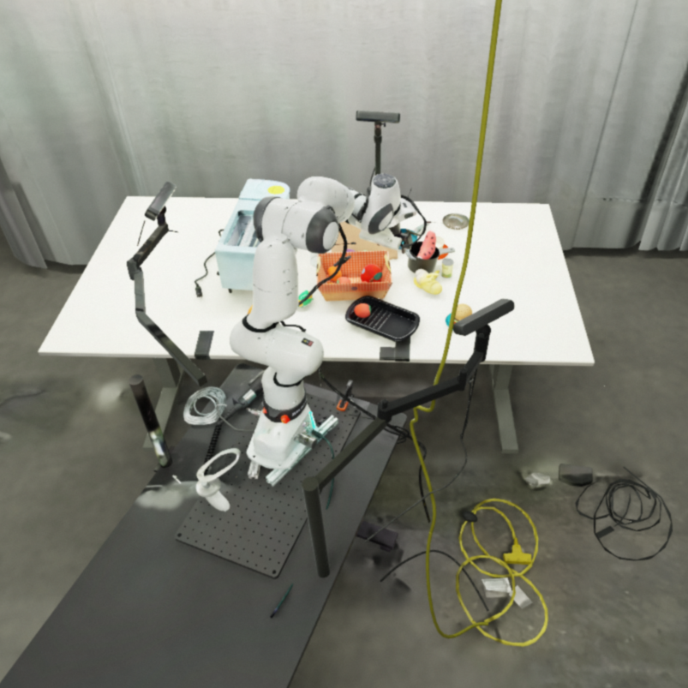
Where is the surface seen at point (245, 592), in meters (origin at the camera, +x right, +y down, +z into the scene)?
(-0.241, 0.614, 1.623)

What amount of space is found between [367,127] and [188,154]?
2.884 feet

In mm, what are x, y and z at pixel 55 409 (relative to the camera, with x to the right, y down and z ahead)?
(-1304, 289, 2990)

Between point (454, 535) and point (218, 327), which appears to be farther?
point (454, 535)

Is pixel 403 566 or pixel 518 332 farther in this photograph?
pixel 403 566

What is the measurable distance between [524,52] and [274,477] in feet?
7.107

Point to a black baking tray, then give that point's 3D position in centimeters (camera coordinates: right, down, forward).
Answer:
(390,318), at (16.4, -9.2, 219.8)

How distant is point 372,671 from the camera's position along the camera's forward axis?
215.3cm

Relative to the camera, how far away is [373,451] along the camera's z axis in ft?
6.165

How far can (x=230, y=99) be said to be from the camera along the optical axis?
2.814 m

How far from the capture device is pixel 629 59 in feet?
8.890

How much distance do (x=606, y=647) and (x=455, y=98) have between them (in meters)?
2.336

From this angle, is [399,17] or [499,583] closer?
[499,583]

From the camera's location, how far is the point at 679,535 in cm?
239.3

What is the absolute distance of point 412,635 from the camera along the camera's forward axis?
2.220 metres

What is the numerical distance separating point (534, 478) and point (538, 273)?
86.6cm

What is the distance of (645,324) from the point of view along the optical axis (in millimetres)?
3167

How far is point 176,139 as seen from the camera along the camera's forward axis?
299.4 centimetres
